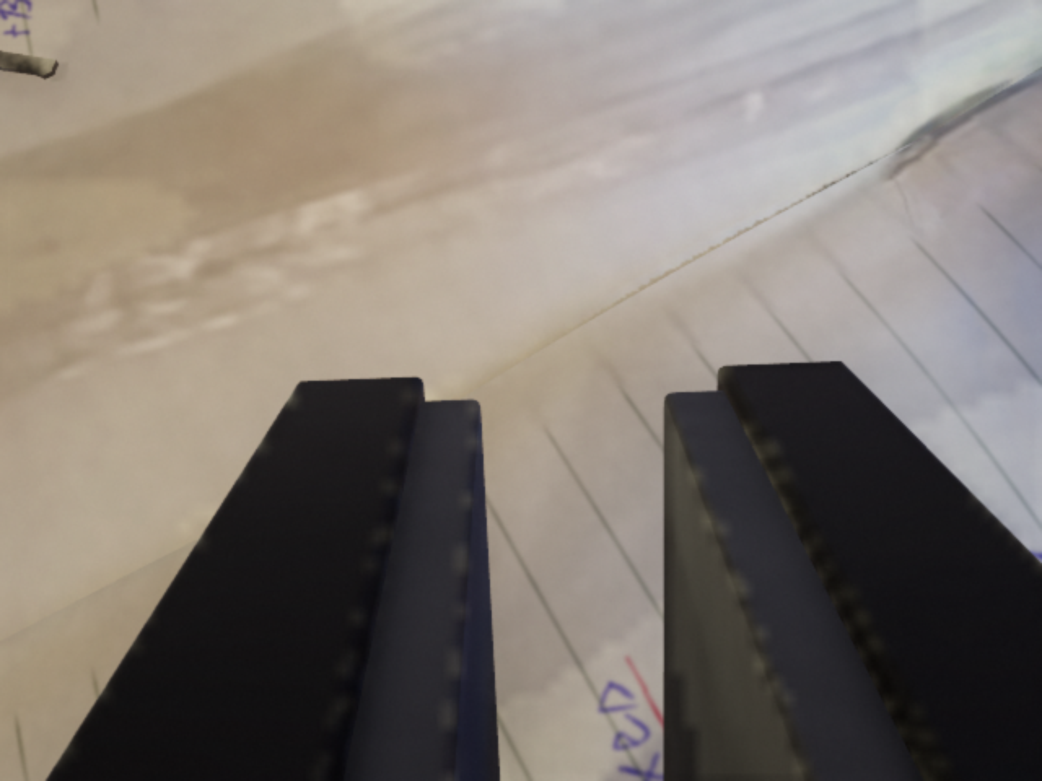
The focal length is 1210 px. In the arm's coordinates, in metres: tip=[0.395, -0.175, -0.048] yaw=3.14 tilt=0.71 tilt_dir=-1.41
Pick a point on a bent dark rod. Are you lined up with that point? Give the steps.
Bent dark rod: pixel (39, 69)
Spot straight below the gripper: (615, 675)
Gap right in the image ≈ -0.050 m
Gap up in the image ≈ 0.058 m
Image right, in the arm's axes = (cos(yaw), sin(yaw)) = (cos(3.14), sin(3.14)) = (-1.000, 0.002)
Image up, in the arm's axes = (-sin(yaw), cos(yaw)) = (-0.002, -1.000)
Move = gap right · image right + gap up · image up = -0.050 · (-1.000, 0.002) + 0.058 · (-0.002, -1.000) = (0.050, -0.058) m
Target = tip + move = (0.395, -0.175) + (0.050, -0.058) = (0.445, -0.233) m
Distance to move = √(0.050² + (-0.058)²) = 0.077 m
Lined up (within 0.02 m)? 0.077 ≥ 0.02, so no
